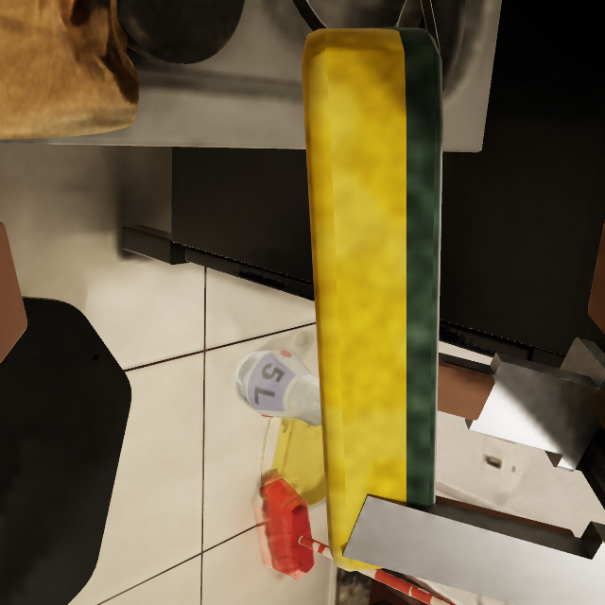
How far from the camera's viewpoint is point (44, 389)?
2.809 feet

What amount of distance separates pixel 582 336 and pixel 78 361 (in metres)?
0.613

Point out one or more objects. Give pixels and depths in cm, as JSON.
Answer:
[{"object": "big clear bottle", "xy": [268, 381], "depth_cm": 142.3}]

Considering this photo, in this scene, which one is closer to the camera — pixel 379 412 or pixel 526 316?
pixel 379 412

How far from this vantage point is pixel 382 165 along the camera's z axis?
0.108 metres

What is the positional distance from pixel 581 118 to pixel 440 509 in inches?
22.64

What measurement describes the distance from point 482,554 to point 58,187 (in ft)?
3.676

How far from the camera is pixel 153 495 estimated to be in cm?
144.5

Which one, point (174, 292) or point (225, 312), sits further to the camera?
point (225, 312)

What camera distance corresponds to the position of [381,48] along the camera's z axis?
0.341 feet

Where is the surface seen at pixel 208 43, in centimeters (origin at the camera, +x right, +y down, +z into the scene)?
(-4.5, -12.3, 31.9)

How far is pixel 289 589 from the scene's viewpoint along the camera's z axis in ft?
6.173

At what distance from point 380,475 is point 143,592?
1.537 metres

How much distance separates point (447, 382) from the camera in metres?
0.203

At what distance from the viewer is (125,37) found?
11.61 inches

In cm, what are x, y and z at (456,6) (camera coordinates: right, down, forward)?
(9.7, -18.8, 42.5)

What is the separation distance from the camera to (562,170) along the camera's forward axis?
0.637 meters

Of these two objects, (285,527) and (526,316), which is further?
(285,527)
